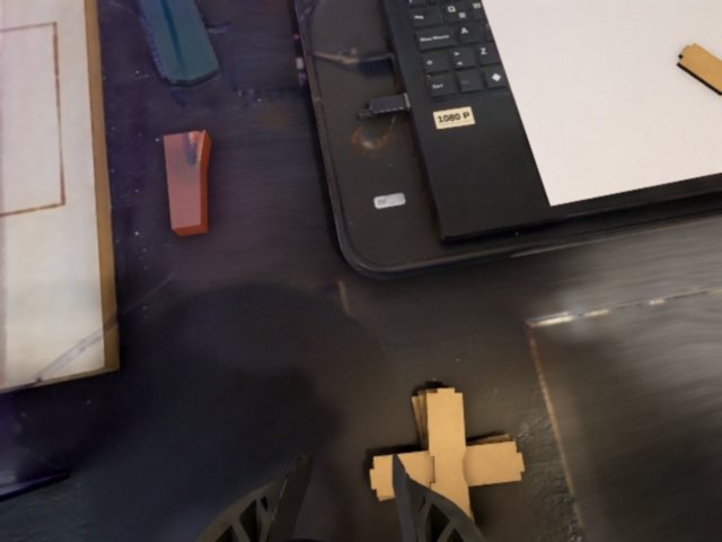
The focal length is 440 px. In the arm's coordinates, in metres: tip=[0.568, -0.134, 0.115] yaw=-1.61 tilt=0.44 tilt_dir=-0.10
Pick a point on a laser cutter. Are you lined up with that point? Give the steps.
Laser cutter: pixel (3, 496)
Spot straight below the gripper: (345, 430)
Error right in the picture ≈ -0.162 m
Error up in the picture ≈ -0.024 m
Picture right, in the arm's axes = (cos(yaw), sin(yaw)) = (cos(-1.61), sin(-1.61)) = (-0.039, -0.999)
Picture up, in the arm's axes = (-sin(yaw), cos(yaw)) = (0.999, -0.039)
Move = error right × picture right + error up × picture up = -0.162 × (-0.039, -0.999) + (-0.024) × (0.999, -0.039) = (-0.018, 0.163) m
New position = tip + move = (0.568, -0.134) + (-0.018, 0.163) = (0.550, 0.029) m
Distance to move = √((-0.018)² + 0.163²) = 0.164 m
Lined up (within 0.02 m)? 0.164 ≥ 0.02, so no
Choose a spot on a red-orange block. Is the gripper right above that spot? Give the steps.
Red-orange block: pixel (186, 172)
Spot straight below the gripper: (345, 430)
Error right in the picture ≈ -0.108 m
Error up in the picture ≈ 0.164 m
Picture right, in the arm's axes = (cos(yaw), sin(yaw)) = (cos(-1.61), sin(-1.61)) = (-0.039, -0.999)
Picture up, in the arm's axes = (-sin(yaw), cos(yaw)) = (0.999, -0.039)
Move = error right × picture right + error up × picture up = -0.108 × (-0.039, -0.999) + 0.164 × (0.999, -0.039) = (0.168, 0.101) m
New position = tip + move = (0.568, -0.134) + (0.168, 0.101) = (0.736, -0.033) m
Distance to move = √(0.168² + 0.101²) = 0.196 m
Lined up (within 0.02 m)? 0.196 ≥ 0.02, so no
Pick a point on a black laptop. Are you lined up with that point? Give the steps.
Black laptop: pixel (437, 77)
Spot straight below the gripper: (345, 430)
Error right in the picture ≈ 0.058 m
Error up in the picture ≈ 0.226 m
Picture right, in the arm's axes = (cos(yaw), sin(yaw)) = (cos(-1.61), sin(-1.61)) = (-0.039, -0.999)
Picture up, in the arm's axes = (-sin(yaw), cos(yaw)) = (0.999, -0.039)
Move = error right × picture right + error up × picture up = 0.058 × (-0.039, -0.999) + 0.226 × (0.999, -0.039) = (0.224, -0.067) m
New position = tip + move = (0.568, -0.134) + (0.224, -0.067) = (0.792, -0.201) m
Distance to move = √(0.224² + (-0.067)²) = 0.234 m
Lined up (within 0.02 m)? 0.234 ≥ 0.02, so no
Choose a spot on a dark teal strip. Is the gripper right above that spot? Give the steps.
Dark teal strip: pixel (184, 34)
Spot straight below the gripper: (345, 430)
Error right in the picture ≈ -0.123 m
Error up in the picture ≈ 0.280 m
Picture right, in the arm's axes = (cos(yaw), sin(yaw)) = (cos(-1.61), sin(-1.61)) = (-0.039, -0.999)
Picture up, in the arm's axes = (-sin(yaw), cos(yaw)) = (0.999, -0.039)
Move = error right × picture right + error up × picture up = -0.123 × (-0.039, -0.999) + 0.280 × (0.999, -0.039) = (0.285, 0.112) m
New position = tip + move = (0.568, -0.134) + (0.285, 0.112) = (0.853, -0.022) m
Distance to move = √(0.285² + 0.112²) = 0.306 m
Lined up (within 0.02 m)? 0.306 ≥ 0.02, so no
